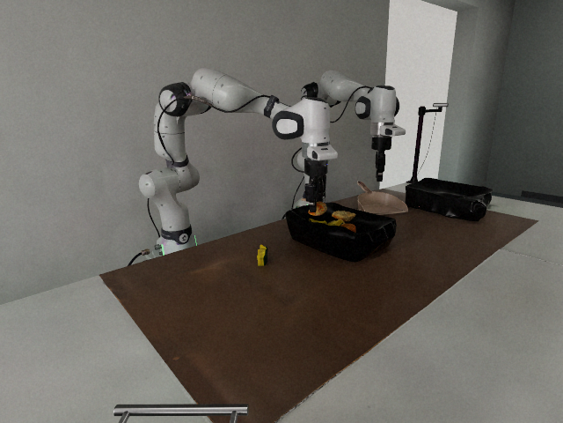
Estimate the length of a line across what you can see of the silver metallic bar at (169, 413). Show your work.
Physical size ~ 15.6 cm
Endpoints: (113, 413), (248, 413)
Size in pixels = 248 - 113 = 135 px
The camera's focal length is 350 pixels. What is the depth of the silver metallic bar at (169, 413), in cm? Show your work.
Distance from the camera = focal length * physical size / size in pixels = 350 * 15.6 / 135 = 40.4 cm
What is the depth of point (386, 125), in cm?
127.3
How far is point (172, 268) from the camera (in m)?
1.144
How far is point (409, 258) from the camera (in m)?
1.172
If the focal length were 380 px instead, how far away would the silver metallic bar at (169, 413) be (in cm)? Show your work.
Distance from the camera = focal length * physical size / size in pixels = 380 * 15.6 / 135 = 43.9 cm
